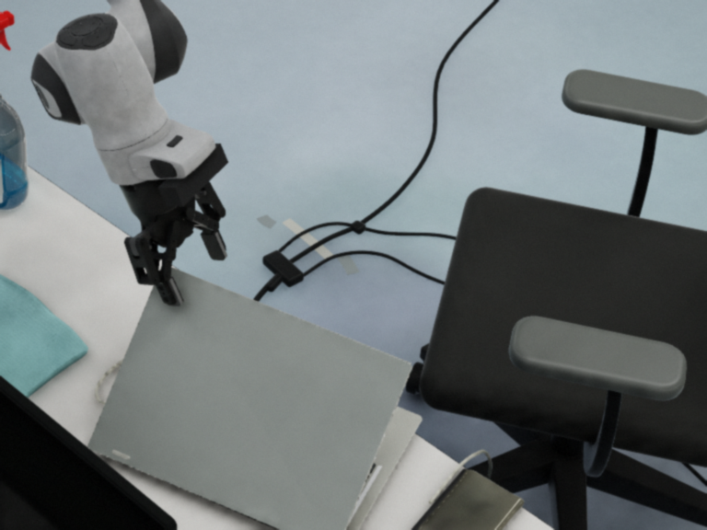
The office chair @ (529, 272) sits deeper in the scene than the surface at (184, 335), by 0.70 m.
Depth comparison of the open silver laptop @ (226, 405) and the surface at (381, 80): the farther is the surface at (381, 80).
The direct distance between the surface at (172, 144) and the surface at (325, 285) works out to 1.47 m.
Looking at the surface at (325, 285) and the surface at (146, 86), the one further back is the surface at (325, 285).
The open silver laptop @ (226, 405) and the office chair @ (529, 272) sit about 0.86 m from each other.
